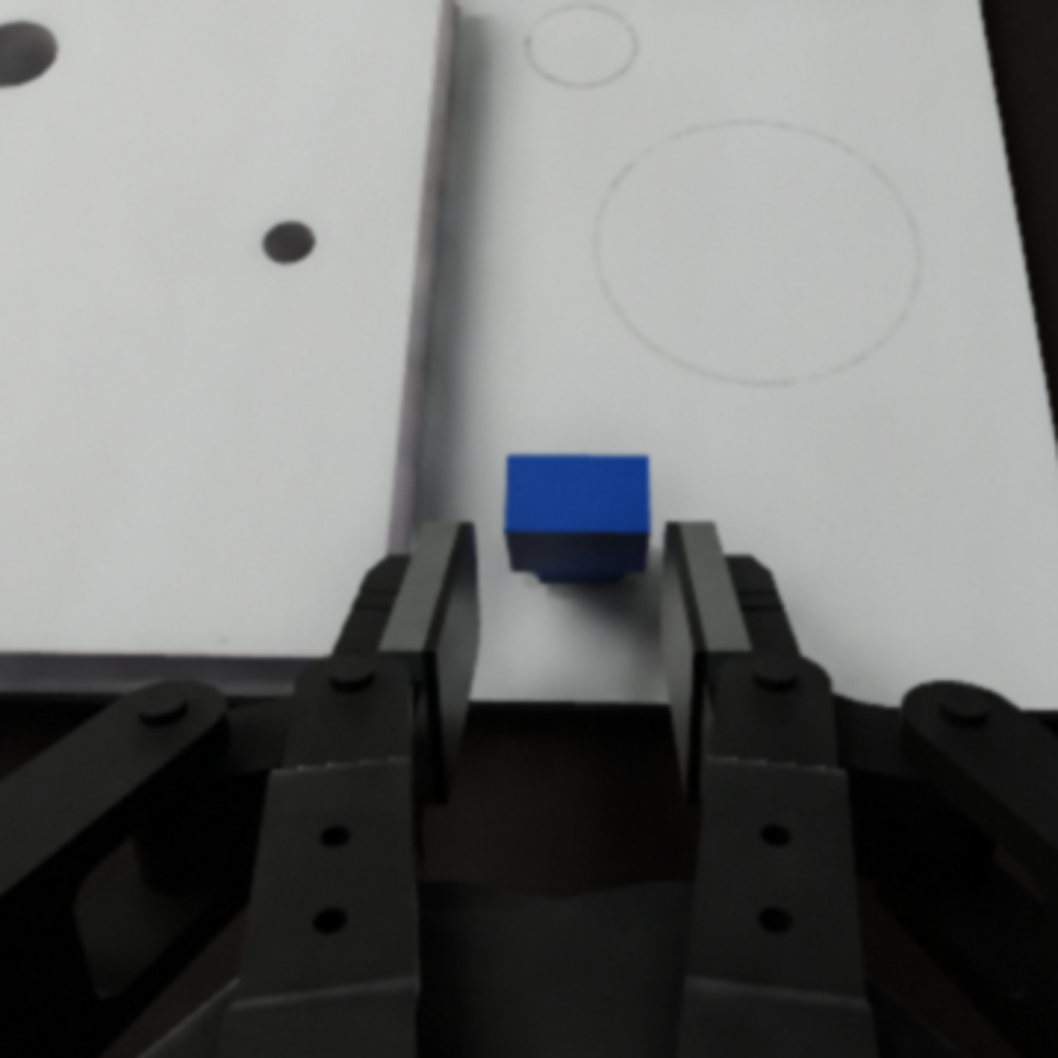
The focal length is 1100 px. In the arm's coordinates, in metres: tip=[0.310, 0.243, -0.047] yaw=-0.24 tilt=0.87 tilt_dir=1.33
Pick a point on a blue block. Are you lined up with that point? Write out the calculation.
Blue block: at (608, 502)
Where the gripper would land if lowered vertically: (571, 649)
Gap right in the picture ≈ 0.006 m
Gap up in the picture ≈ 0.014 m
Picture right, in the arm's axes = (cos(yaw), sin(yaw)) = (cos(-0.24), sin(-0.24)) = (0.971, -0.238)
Picture up, in the arm's axes = (-sin(yaw), cos(yaw)) = (0.238, 0.971)
Move = gap right · picture right + gap up · picture up = 0.006 · (0.971, -0.238) + 0.014 · (0.238, 0.971) = (0.009, 0.012) m
New position = tip + move = (0.310, 0.243) + (0.009, 0.012) = (0.319, 0.255) m
Length of the move = √(0.009² + 0.012²) = 0.015 m
Lined up (within 0.02 m)? 0.015 < 0.02, so yes
